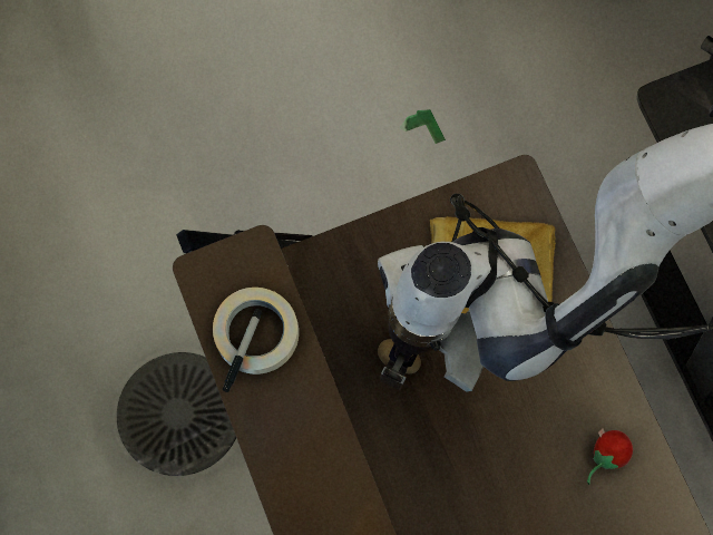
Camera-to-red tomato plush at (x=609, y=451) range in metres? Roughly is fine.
Approximately 2.3 metres.

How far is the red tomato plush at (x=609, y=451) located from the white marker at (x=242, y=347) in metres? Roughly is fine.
Approximately 0.5 metres.

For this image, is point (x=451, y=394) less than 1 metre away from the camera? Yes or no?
No.

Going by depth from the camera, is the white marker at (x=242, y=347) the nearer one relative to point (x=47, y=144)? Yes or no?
Yes.

